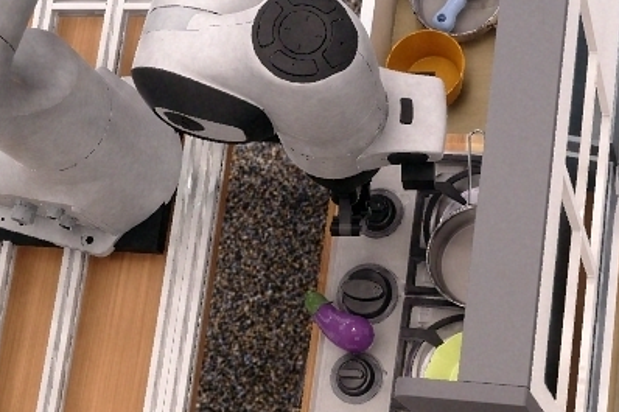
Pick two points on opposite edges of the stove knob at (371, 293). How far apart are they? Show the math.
Actual span ~ 4.7 cm
Opposite edges: (340, 293), (391, 293)
Span in pixels = 391 - 340 = 51 px
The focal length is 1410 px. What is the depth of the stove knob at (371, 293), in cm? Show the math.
Distance = focal length * actual span / span in pixels = 1410 * 4.7 / 51 = 129.9 cm
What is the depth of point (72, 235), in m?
1.391
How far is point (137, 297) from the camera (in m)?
1.385
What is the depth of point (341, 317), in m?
1.275
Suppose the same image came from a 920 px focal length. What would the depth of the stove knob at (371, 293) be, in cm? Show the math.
Distance = focal length * actual span / span in pixels = 920 * 4.7 / 51 = 84.8 cm
